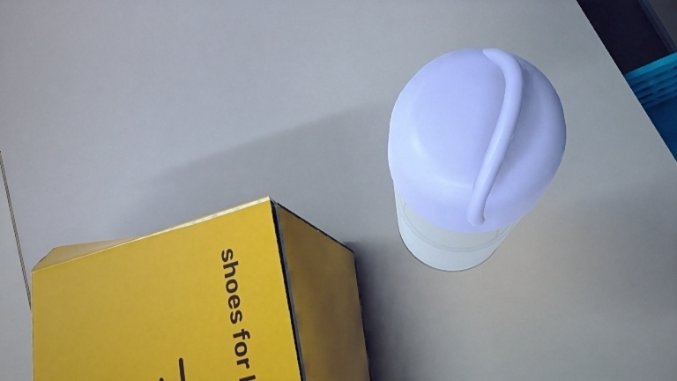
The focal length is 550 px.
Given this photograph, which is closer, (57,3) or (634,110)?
(634,110)

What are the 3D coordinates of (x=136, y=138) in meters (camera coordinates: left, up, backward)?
(0.138, 0.036, -0.378)

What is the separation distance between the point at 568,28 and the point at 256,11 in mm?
211

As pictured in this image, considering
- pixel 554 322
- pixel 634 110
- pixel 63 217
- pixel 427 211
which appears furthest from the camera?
pixel 63 217

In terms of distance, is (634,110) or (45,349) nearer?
(45,349)

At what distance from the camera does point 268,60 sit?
1.253ft

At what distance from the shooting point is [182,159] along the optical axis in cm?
37.0

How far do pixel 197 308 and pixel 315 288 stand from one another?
58mm

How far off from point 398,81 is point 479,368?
0.603ft

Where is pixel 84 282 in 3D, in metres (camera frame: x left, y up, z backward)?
(0.123, -0.044, -0.267)

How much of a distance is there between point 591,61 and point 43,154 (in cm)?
37.1

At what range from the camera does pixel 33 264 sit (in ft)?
1.190

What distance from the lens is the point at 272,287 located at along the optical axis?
0.835 ft

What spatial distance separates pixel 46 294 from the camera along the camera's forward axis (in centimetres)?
26.9

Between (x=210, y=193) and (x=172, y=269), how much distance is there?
0.104 meters

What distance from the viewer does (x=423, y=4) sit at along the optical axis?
1.241 ft

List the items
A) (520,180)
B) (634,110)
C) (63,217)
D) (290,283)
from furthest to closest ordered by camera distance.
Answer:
(63,217)
(634,110)
(290,283)
(520,180)

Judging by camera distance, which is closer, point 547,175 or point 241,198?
point 547,175

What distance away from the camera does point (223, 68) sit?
0.385 meters

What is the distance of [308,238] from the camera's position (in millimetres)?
286

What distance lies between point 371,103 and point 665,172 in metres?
0.181

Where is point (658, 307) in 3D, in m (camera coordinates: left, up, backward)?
(-0.178, -0.065, -0.307)

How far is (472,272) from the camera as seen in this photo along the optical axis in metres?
0.325
